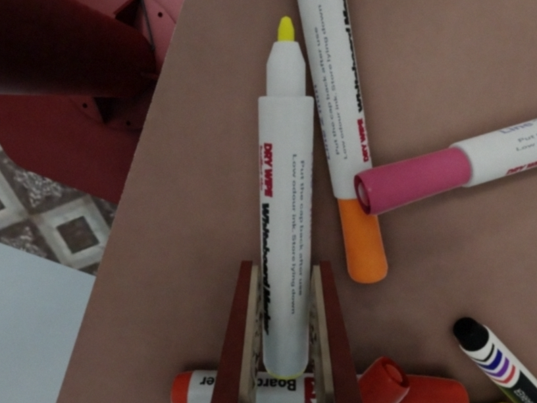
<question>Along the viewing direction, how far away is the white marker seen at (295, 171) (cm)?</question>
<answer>9.5 centimeters</answer>
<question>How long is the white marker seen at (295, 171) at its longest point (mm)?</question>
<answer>113 millimeters</answer>
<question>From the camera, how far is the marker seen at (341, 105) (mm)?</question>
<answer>115 millimeters</answer>
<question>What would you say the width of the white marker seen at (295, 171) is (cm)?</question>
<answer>1.6 centimeters</answer>
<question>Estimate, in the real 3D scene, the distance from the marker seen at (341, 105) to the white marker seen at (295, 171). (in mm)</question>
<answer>36 millimeters</answer>
